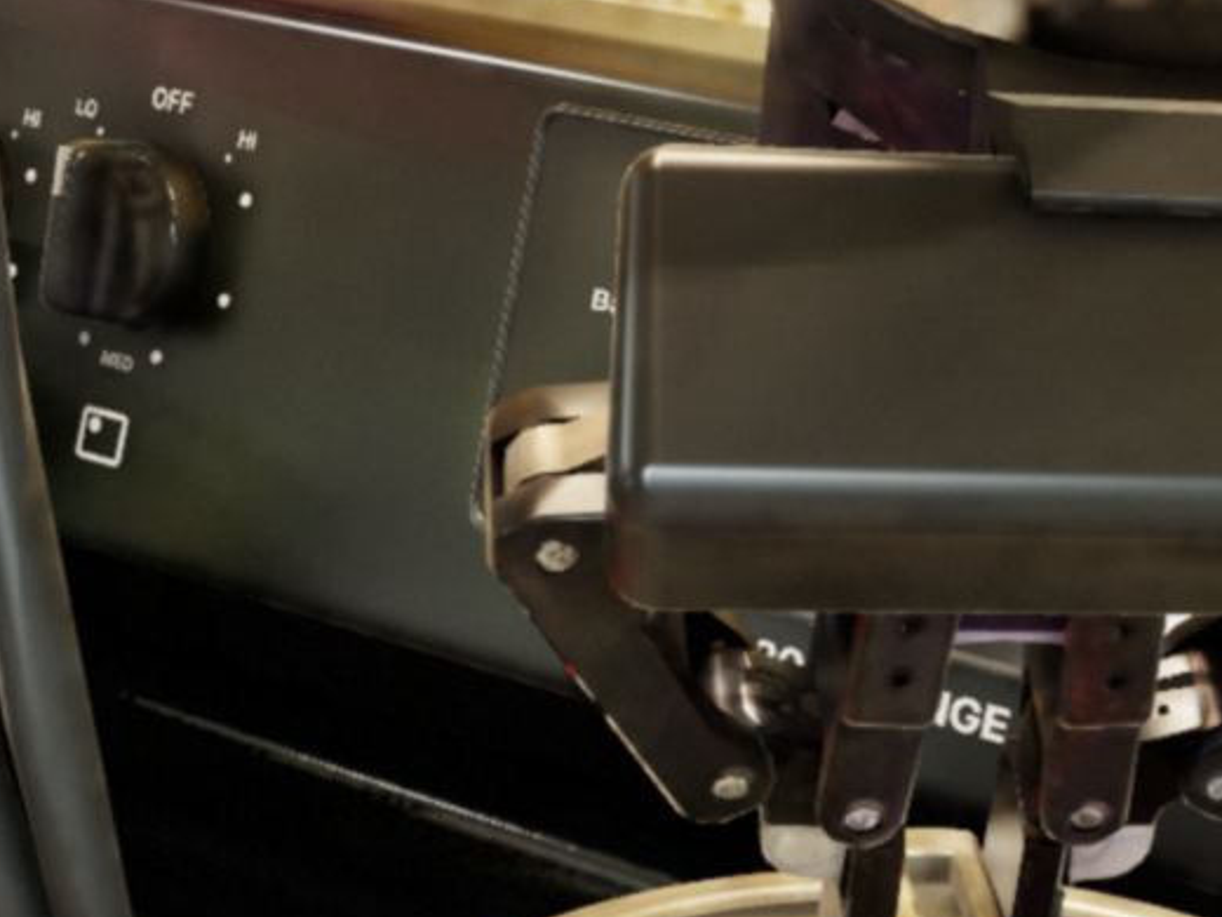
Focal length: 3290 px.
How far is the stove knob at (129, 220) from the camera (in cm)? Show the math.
Actual span: about 4.6 cm
Edges: (115, 326), (140, 141)
Apparent span = sqrt((140 - 115)^2 + (326 - 141)^2) = 187 px
Distance from the camera = focal length * actual span / apparent span = 3290 * 4.6 / 187 = 80.9 cm
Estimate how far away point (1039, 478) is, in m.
0.286
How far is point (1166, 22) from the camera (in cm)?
32.2
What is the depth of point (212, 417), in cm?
80.8
